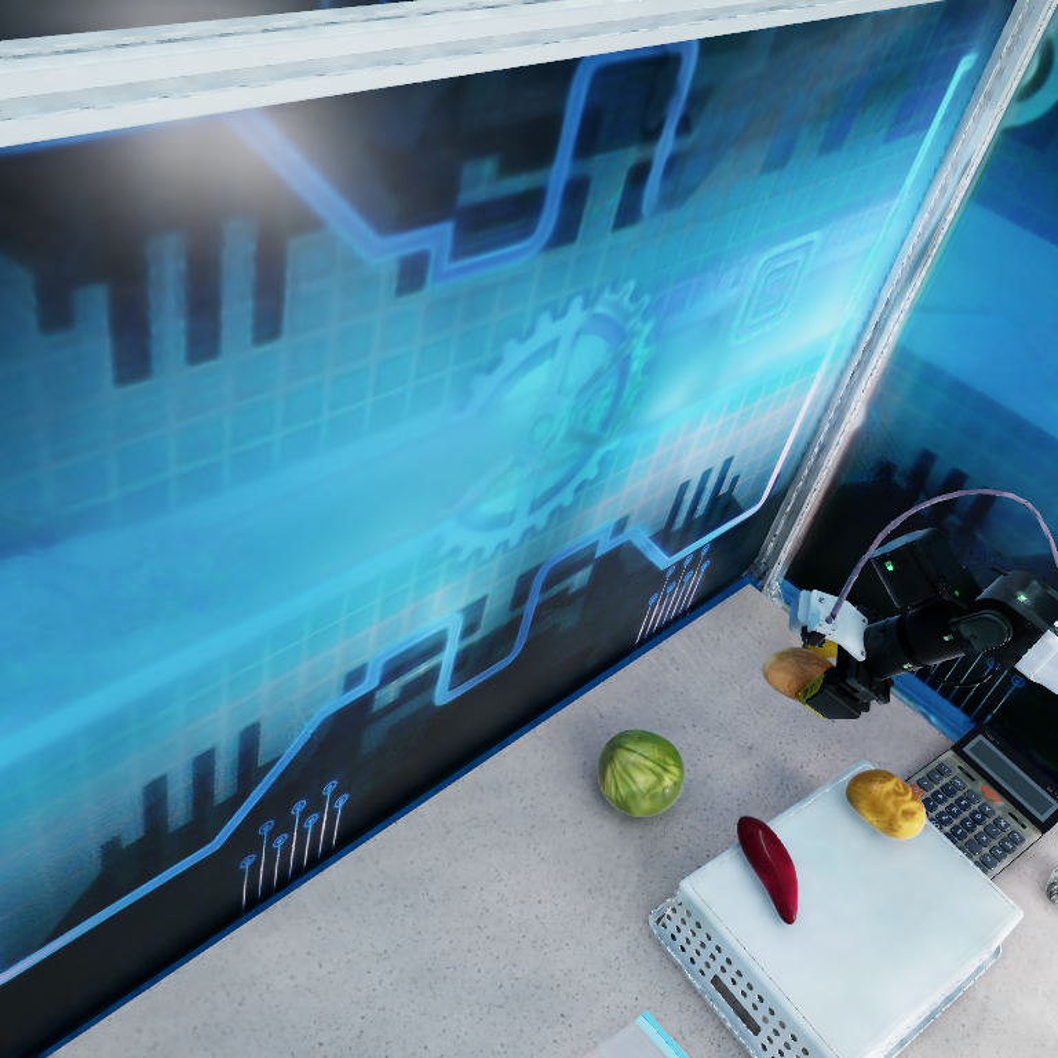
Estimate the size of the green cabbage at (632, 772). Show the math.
Real span ≈ 9.8 cm
Opposite edges: (597, 772), (684, 772)
Span in pixels = 684 - 597 = 87 px
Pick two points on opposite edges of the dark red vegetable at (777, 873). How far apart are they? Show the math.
Real span ≈ 10.5 cm
Opposite edges: (744, 815), (797, 907)
Span in pixels = √((797 - 744)² + (907 - 815)²) = 106 px
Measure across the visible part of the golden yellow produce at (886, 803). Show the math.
Real span ≈ 6.0 cm
Opposite edges: (868, 822), (906, 784)
Span in pixels = √((906 - 868)² + (822 - 784)²) = 54 px
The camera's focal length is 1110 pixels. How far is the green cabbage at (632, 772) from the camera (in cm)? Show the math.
Depth = focal length × real span / span in pixels = 1110 × 9.8 / 87 = 125.0 cm
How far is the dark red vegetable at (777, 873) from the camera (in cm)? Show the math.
Depth = focal length × real span / span in pixels = 1110 × 10.5 / 106 = 110.0 cm
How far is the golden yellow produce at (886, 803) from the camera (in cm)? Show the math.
Depth = focal length × real span / span in pixels = 1110 × 6.0 / 54 = 123.3 cm
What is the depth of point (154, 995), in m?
1.02
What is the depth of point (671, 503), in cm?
127.2
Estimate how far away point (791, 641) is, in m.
1.54
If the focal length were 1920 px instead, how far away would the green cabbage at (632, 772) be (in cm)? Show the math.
Depth = focal length × real span / span in pixels = 1920 × 9.8 / 87 = 216.3 cm
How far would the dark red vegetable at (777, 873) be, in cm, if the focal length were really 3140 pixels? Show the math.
Depth = focal length × real span / span in pixels = 3140 × 10.5 / 106 = 311.0 cm
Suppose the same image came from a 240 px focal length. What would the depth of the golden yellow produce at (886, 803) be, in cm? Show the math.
Depth = focal length × real span / span in pixels = 240 × 6.0 / 54 = 26.7 cm
